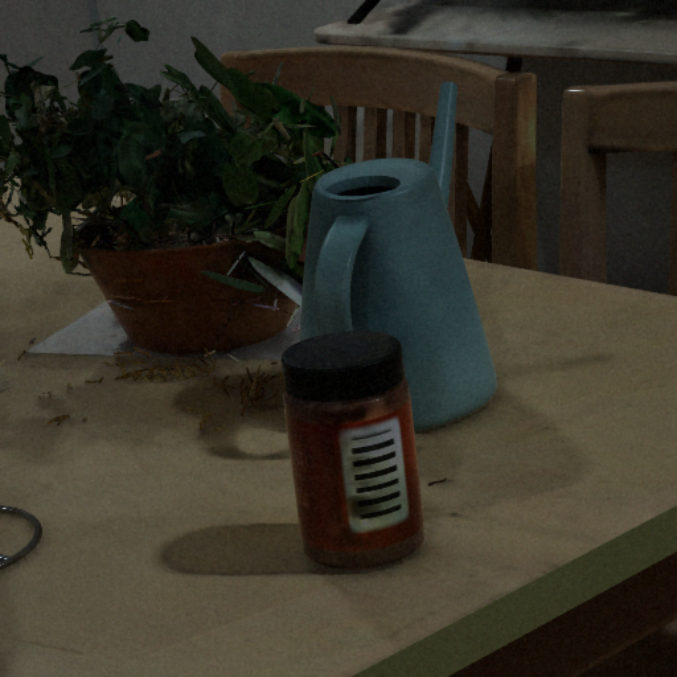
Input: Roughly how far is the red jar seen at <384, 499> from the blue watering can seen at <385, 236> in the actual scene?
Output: ~0.9 ft
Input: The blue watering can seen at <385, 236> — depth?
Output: Its depth is about 4.7 ft.
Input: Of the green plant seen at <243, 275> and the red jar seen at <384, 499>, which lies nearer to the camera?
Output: Closer: the red jar
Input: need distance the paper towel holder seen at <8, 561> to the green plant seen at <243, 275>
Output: Straight line: 1.3 ft.
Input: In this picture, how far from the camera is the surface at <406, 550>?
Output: 4.1 ft from the camera.
